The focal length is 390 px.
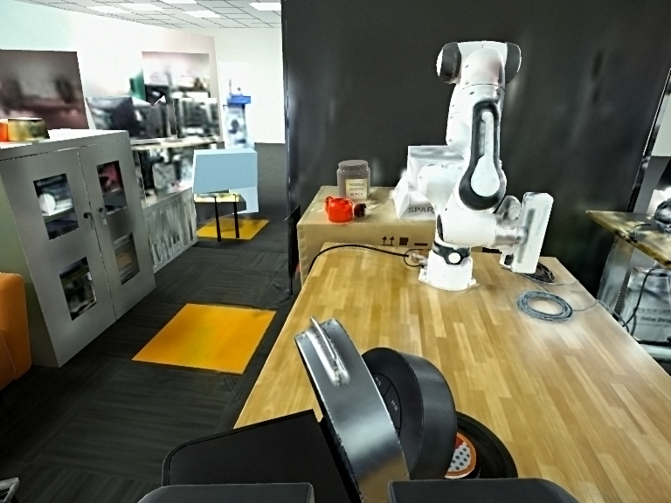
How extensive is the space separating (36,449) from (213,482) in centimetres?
175.9

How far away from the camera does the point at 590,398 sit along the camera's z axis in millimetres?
803

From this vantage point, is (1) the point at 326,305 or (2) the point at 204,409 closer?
(1) the point at 326,305

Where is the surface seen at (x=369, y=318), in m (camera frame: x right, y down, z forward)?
(0.093, 0.186, 1.078)

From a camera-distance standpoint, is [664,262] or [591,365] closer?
[591,365]

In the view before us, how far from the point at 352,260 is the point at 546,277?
0.675 metres

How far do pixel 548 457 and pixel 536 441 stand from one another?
0.033 meters

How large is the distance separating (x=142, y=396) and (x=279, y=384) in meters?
1.300

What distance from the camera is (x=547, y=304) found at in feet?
3.821

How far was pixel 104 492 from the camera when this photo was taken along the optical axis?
1367 mm

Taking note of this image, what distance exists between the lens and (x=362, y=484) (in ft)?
0.752

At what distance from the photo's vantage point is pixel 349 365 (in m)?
0.240

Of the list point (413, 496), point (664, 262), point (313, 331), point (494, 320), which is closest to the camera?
point (413, 496)

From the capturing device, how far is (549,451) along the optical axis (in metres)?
0.681

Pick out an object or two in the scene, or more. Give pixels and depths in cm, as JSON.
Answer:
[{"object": "coiled grey cable", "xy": [539, 313], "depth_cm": 108.8}, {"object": "red container", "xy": [336, 210], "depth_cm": 161.1}, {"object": "grey jar", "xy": [355, 182], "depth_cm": 187.7}]

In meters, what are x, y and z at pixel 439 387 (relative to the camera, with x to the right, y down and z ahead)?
(0.076, 0.099, 0.283)

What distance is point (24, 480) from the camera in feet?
4.610

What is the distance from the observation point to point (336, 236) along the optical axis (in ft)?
5.521
